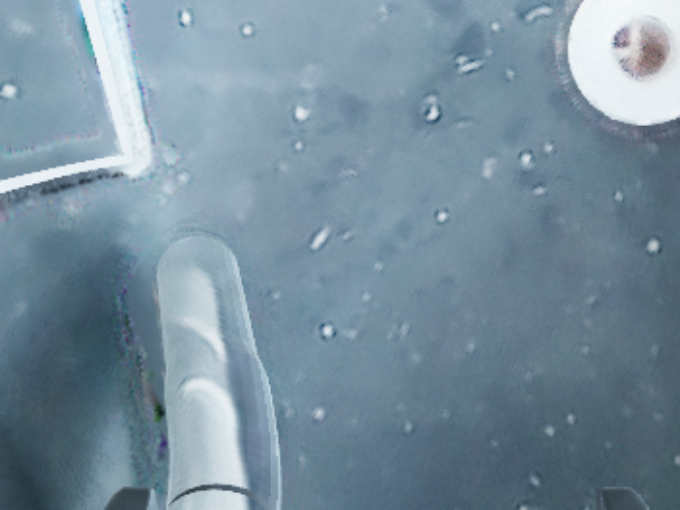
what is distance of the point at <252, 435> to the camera The point at <252, 435> sits about 30.0 centimetres away.
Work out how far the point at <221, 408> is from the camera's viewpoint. Depth: 30.3 centimetres.
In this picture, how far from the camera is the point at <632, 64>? Close to 51.0 centimetres.
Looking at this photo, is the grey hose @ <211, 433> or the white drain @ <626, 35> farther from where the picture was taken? The white drain, by depth.
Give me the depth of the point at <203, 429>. 29.9 centimetres.
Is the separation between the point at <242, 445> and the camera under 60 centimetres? yes
